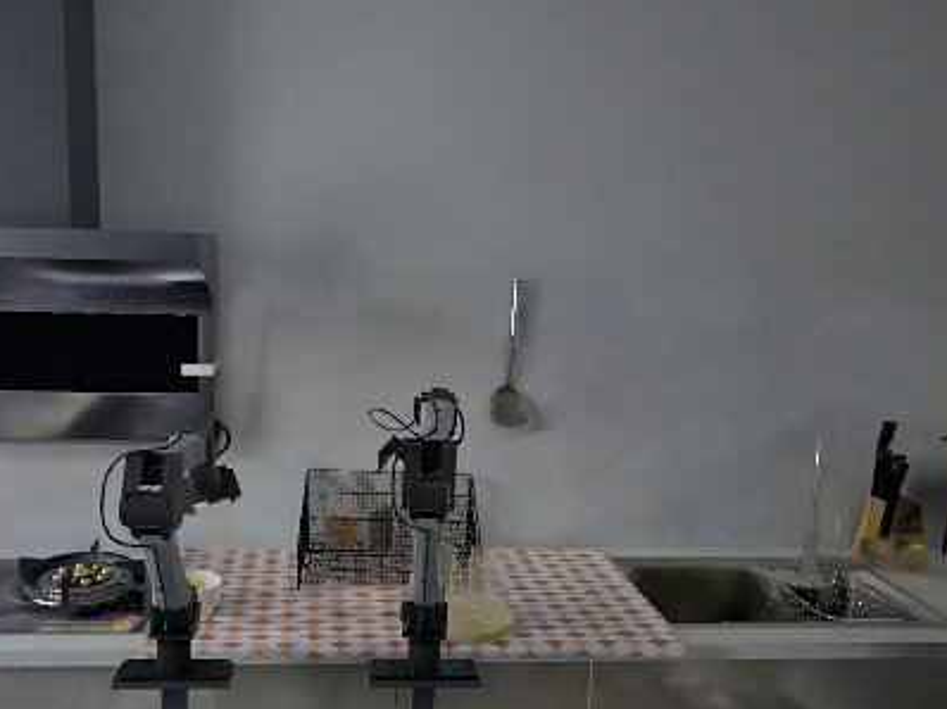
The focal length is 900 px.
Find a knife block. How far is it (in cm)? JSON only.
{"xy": [883, 524], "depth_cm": 234.5}
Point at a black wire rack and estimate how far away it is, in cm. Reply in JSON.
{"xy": [303, 560], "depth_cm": 207.4}
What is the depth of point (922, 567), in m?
2.35
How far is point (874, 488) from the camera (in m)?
2.38
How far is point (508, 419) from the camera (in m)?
2.35
